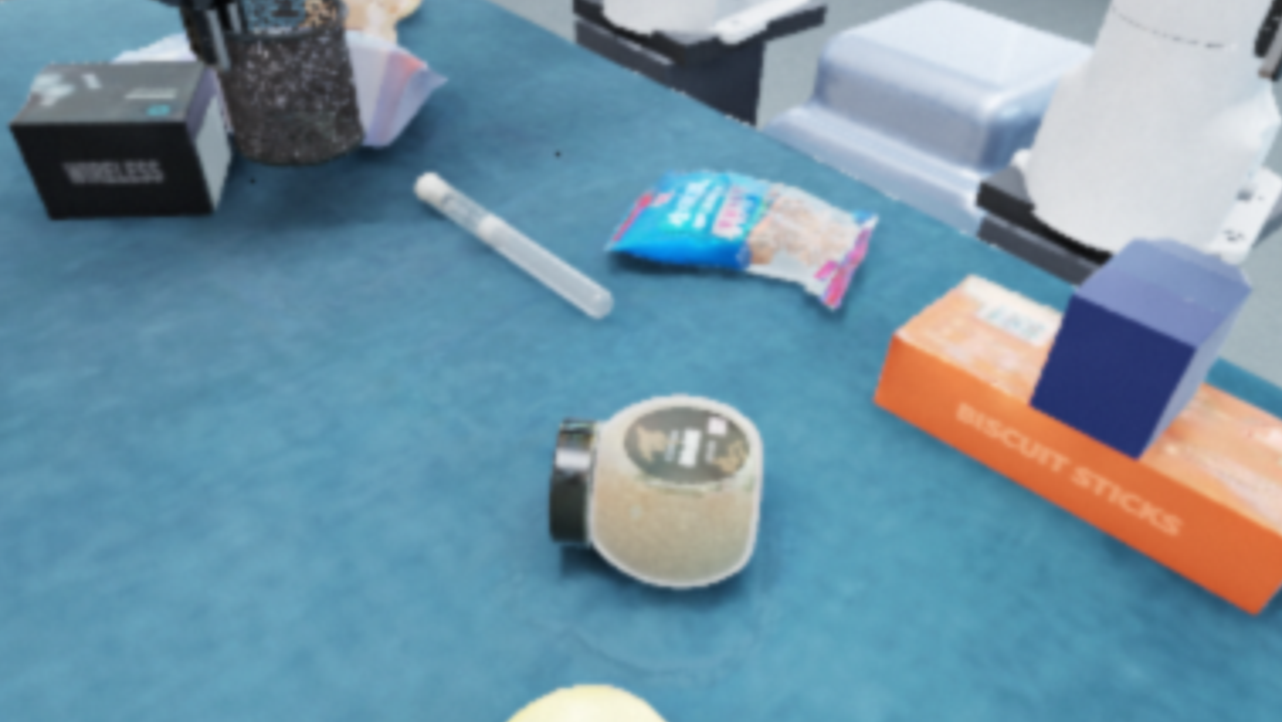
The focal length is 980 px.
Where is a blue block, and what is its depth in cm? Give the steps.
Pixel: (1117, 384)
Edges: (1089, 436), (1186, 244)
Apparent size = sqrt((1186 - 1089)^2 + (436 - 244)^2) = 215 px
Real size ≈ 11.1 cm
Depth = focal length * real size / apparent size = 980 * 11.1 / 215 = 50.6 cm
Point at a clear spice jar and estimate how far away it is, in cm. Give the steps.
Pixel: (666, 520)
Edges: (676, 396), (676, 585)
Apparent size = 585 - 396 = 189 px
Real size ≈ 8.8 cm
Depth = focal length * real size / apparent size = 980 * 8.8 / 189 = 45.6 cm
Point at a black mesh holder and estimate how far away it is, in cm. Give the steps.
Pixel: (273, 144)
Edges: (221, 84), (352, 67)
Apparent size = sqrt((352 - 221)^2 + (84 - 67)^2) = 132 px
Real size ≈ 8.0 cm
Depth = focal length * real size / apparent size = 980 * 8.0 / 132 = 59.4 cm
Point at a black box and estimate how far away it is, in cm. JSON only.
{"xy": [103, 167], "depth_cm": 65.0}
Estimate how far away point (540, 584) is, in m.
0.462
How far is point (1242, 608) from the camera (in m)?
0.474
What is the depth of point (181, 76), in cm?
68.7
